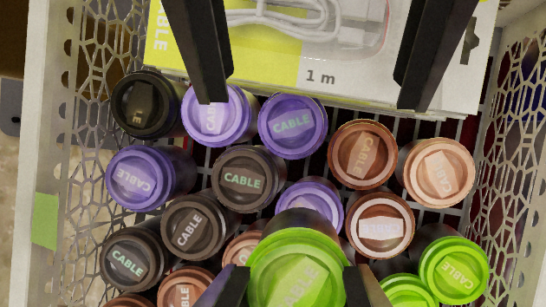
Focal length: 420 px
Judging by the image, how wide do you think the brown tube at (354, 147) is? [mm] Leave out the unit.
52
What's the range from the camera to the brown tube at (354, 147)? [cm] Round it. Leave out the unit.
30
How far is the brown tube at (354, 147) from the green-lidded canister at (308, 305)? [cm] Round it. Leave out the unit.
14
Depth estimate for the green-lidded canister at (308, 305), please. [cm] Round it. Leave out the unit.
19
